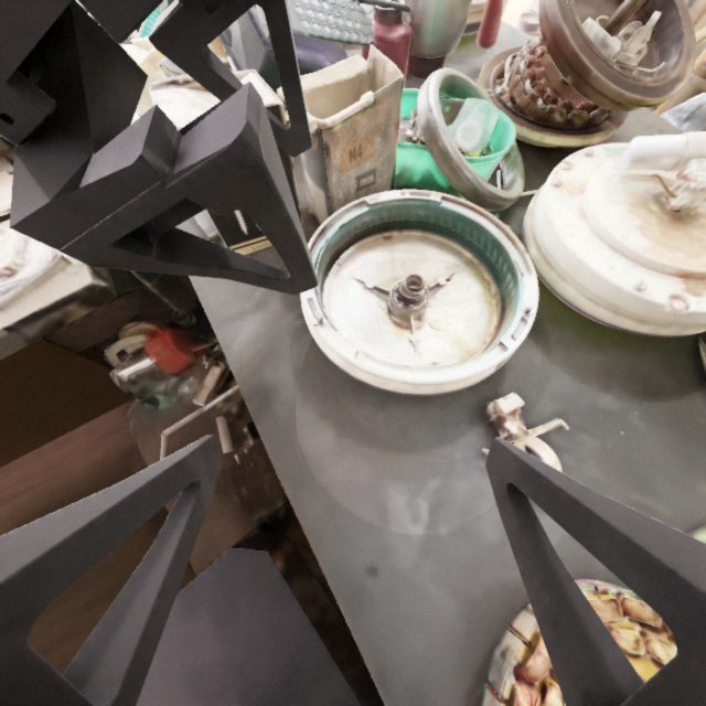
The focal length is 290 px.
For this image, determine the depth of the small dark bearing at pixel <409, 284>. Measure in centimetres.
Looks like 27.4cm.
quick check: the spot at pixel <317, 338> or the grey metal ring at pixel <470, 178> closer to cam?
The spot at pixel <317, 338>, by the look of it.
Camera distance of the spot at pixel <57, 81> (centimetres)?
Maybe 7.8cm.
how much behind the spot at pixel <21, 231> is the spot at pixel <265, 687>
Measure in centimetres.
50.3cm farther.
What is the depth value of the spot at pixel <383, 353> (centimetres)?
Estimated at 26.1cm.
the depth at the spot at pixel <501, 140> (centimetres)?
The spot at pixel <501, 140> sits about 32.3cm away.
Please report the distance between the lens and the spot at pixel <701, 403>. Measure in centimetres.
25.3cm.
